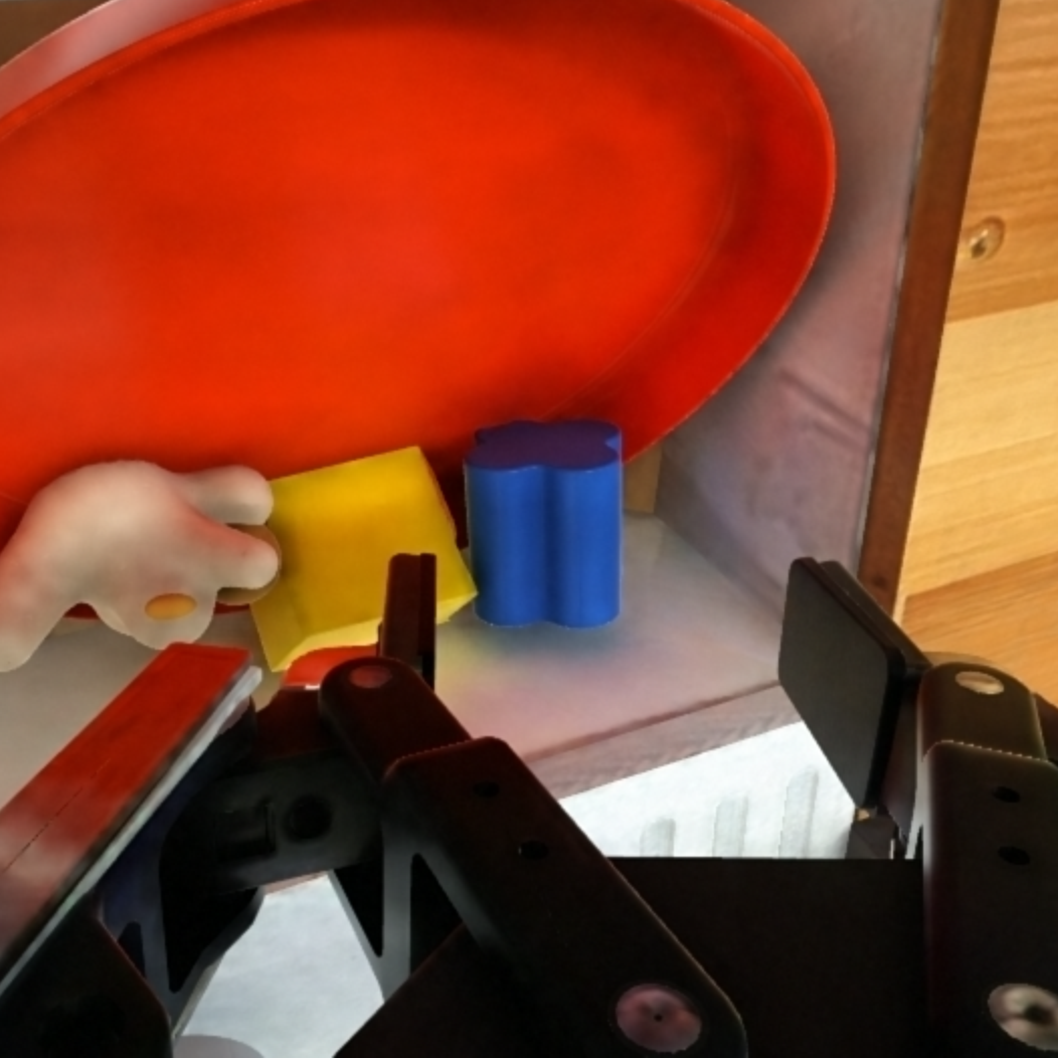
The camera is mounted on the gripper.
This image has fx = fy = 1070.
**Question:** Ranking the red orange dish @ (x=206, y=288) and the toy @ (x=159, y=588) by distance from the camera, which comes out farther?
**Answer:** The toy sits farther back.

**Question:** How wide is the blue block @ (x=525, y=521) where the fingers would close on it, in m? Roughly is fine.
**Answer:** 0.04 m, roughly.

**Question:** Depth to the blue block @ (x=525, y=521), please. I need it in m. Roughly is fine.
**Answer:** Approximately 0.24 m.

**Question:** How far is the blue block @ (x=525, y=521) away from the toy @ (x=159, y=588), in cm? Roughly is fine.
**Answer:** I'd say 8 cm.

